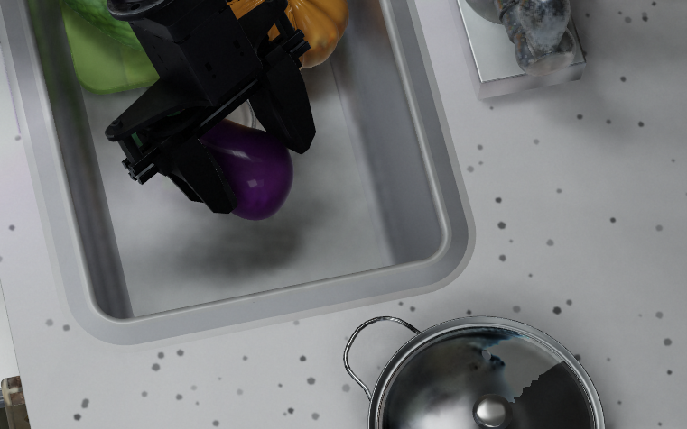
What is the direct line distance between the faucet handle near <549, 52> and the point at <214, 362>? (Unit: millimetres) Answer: 198
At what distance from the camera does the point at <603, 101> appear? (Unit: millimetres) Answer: 1142
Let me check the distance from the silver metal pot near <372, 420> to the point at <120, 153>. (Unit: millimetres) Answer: 220
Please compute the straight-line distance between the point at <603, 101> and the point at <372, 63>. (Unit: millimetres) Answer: 112
